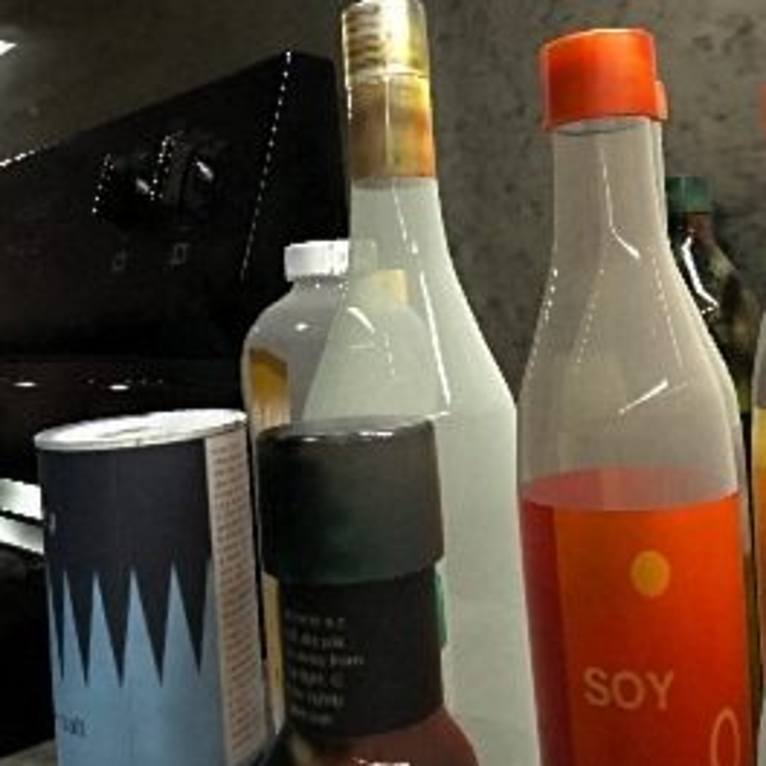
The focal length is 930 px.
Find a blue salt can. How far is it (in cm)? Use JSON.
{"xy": [123, 581], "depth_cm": 35.4}
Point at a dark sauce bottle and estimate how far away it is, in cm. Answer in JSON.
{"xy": [381, 755], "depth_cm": 16.1}
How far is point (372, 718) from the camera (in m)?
0.161
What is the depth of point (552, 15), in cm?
51.4
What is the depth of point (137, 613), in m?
0.354
